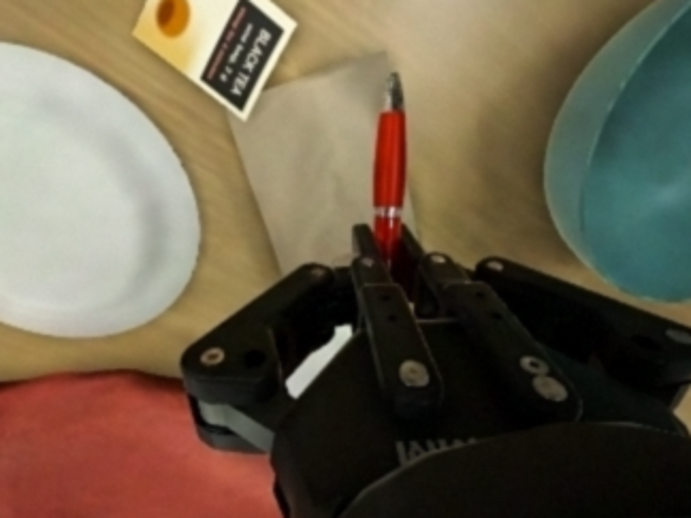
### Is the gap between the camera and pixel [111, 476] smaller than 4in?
No.

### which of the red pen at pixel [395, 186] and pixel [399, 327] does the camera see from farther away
red pen at pixel [395, 186]

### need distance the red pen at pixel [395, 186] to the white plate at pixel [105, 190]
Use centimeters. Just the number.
17.2

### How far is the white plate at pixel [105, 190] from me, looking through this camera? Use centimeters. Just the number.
20.0

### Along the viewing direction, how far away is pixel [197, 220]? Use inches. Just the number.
8.9

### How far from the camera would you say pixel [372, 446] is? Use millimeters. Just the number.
66

